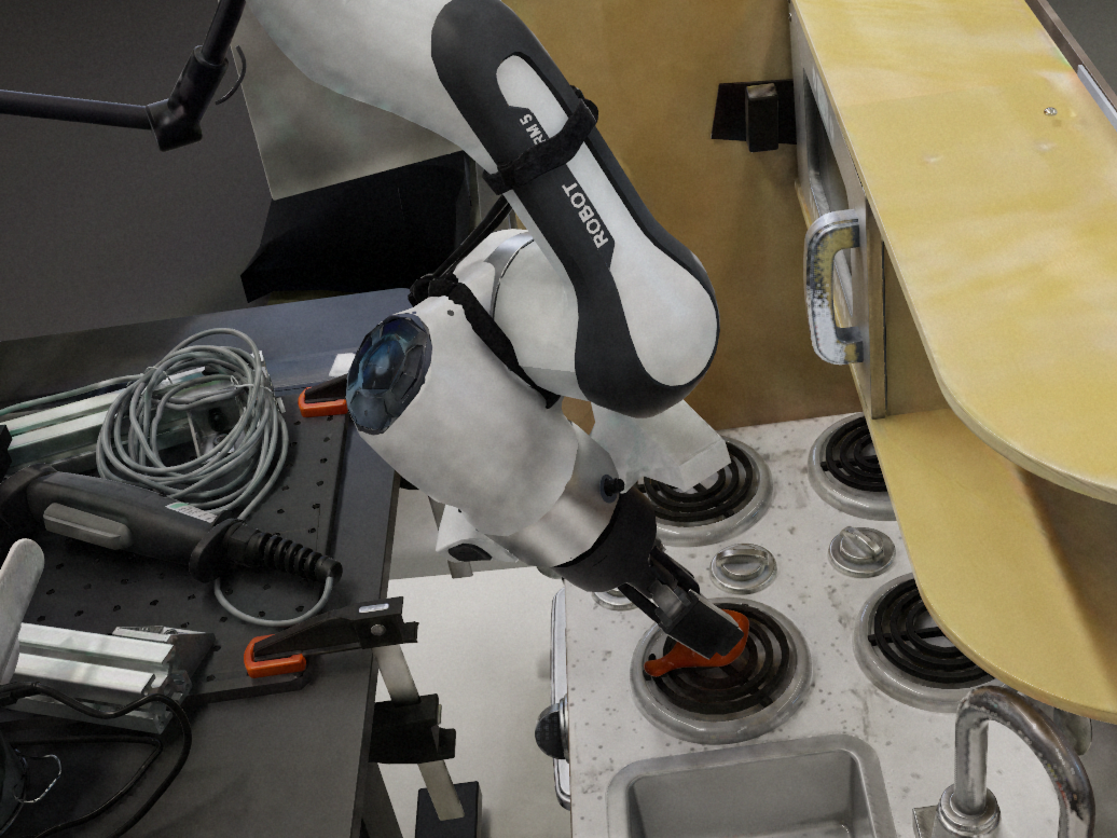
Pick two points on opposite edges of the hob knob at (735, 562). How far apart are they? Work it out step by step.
True size: about 4.1 cm
Edge pixels: (715, 562), (768, 562)
Apparent size = 768 - 715 = 53 px
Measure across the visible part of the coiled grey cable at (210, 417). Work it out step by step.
True size: about 12.3 cm
Edge pixels: (124, 389), (277, 439)
Apparent size = sqrt((277 - 124)^2 + (439 - 389)^2) = 161 px
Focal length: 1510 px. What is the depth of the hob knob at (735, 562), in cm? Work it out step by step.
Depth = focal length * true size / apparent size = 1510 * 4.1 / 53 = 116.8 cm
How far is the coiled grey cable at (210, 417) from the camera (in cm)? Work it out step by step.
Depth = focal length * true size / apparent size = 1510 * 12.3 / 161 = 115.4 cm
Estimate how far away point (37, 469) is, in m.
1.067
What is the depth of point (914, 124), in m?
0.891
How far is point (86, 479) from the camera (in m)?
1.061
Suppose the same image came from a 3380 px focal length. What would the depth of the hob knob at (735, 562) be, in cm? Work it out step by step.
Depth = focal length * true size / apparent size = 3380 * 4.1 / 53 = 261.5 cm
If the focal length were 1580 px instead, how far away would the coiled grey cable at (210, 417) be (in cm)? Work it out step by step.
Depth = focal length * true size / apparent size = 1580 * 12.3 / 161 = 120.7 cm
